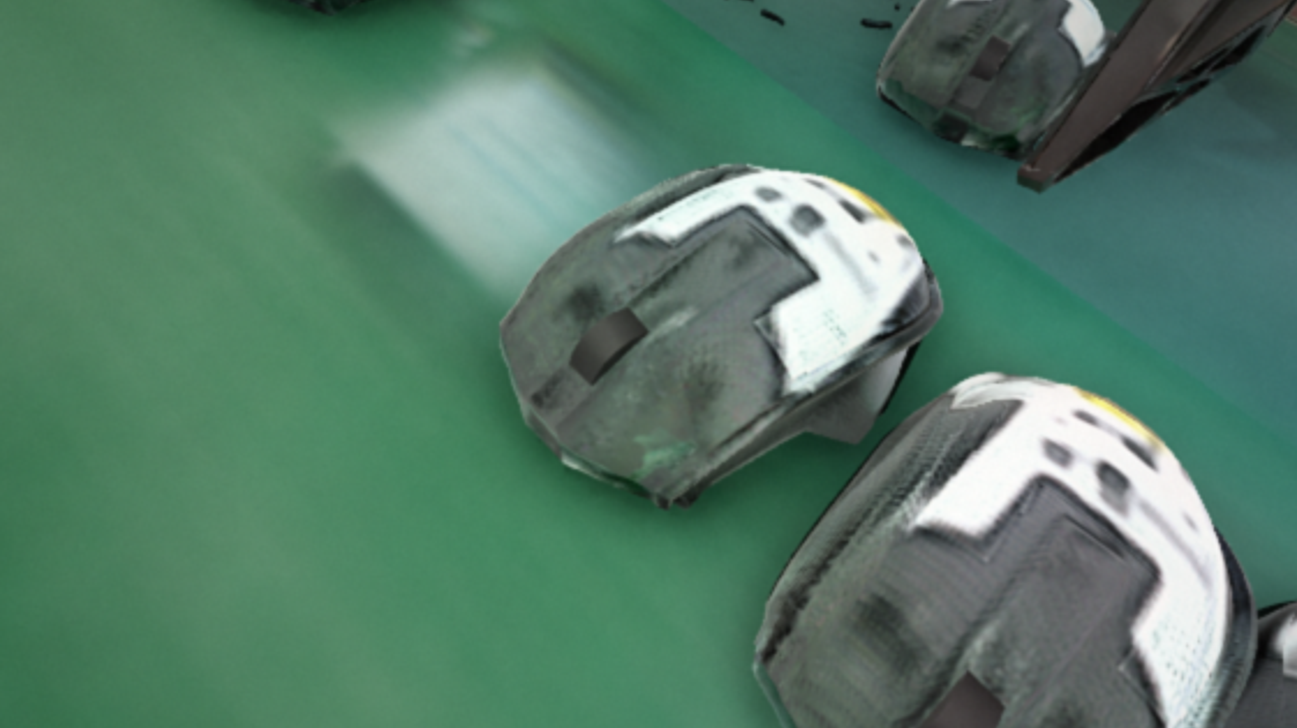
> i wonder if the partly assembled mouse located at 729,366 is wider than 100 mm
no
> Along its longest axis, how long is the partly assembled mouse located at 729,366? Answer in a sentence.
In real life, the partly assembled mouse located at 729,366 is about 95 mm long.
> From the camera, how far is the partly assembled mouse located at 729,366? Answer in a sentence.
The partly assembled mouse located at 729,366 sits 128 mm from the camera.
